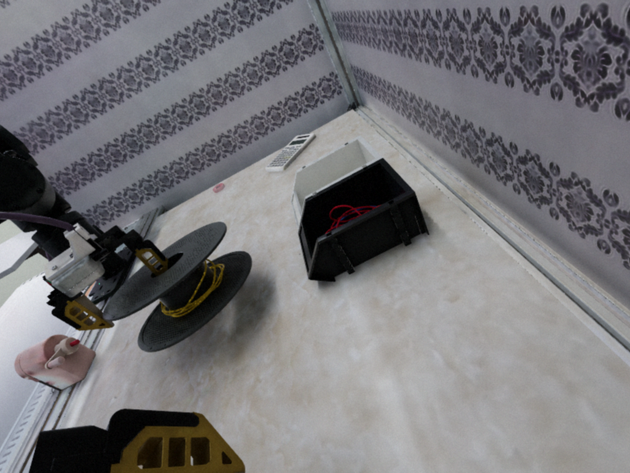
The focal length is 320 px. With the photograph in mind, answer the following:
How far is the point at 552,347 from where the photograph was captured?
0.278 meters

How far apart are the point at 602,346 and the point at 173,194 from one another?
3.680 ft

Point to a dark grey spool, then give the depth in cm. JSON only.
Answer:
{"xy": [203, 244], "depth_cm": 45.7}

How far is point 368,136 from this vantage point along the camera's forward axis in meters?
0.759

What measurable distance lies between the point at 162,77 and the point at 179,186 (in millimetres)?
328

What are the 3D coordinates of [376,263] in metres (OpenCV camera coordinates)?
(0.089, 0.039, 0.453)

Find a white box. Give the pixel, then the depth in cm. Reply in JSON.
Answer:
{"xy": [309, 179], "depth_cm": 61.6}

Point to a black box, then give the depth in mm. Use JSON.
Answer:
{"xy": [346, 255], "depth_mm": 447}

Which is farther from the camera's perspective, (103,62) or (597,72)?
(103,62)

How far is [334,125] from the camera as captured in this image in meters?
0.910

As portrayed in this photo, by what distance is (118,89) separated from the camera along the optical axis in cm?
89.7

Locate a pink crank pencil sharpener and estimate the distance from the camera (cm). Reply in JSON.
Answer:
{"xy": [64, 365], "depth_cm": 55.9}

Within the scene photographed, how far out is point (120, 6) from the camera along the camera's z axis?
797mm

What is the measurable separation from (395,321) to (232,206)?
0.576 metres

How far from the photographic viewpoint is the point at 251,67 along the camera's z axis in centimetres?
91.3

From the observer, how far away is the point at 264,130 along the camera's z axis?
101.8cm

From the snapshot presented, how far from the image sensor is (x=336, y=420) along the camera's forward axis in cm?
32.4

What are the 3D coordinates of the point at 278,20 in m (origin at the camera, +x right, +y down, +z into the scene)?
(-0.097, -0.579, 0.859)

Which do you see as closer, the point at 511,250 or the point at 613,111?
the point at 613,111

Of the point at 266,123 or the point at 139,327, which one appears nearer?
the point at 139,327

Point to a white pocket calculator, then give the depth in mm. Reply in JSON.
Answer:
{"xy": [292, 152], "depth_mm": 873}

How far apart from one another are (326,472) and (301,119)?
0.933 m

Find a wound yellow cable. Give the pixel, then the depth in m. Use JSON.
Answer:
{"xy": [204, 296], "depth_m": 0.460}
